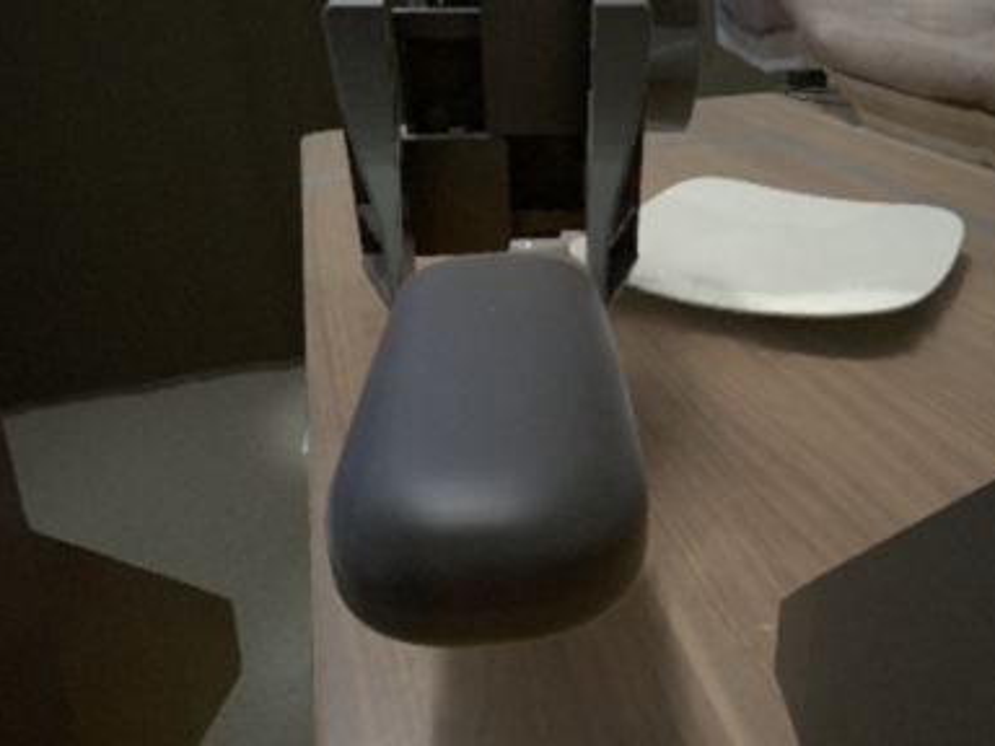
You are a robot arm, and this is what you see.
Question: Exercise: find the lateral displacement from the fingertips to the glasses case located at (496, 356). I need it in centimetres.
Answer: Left: 1.0 centimetres.

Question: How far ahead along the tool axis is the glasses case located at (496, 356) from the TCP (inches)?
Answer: 3.7 inches.

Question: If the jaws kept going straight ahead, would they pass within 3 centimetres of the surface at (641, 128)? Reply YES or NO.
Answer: NO.

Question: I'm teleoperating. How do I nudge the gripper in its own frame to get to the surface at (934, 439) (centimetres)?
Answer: Right: 16.0 centimetres, down: 6.5 centimetres and forward: 22.2 centimetres.

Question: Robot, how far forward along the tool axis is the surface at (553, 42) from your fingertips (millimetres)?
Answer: 226 millimetres.

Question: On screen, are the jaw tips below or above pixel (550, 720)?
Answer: Above.

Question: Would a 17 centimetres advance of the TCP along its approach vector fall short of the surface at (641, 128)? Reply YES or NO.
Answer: YES.

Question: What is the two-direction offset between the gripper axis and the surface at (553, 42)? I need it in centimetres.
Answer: Right: 0.1 centimetres and up: 9.0 centimetres.

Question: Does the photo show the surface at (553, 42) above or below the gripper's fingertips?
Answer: Above.

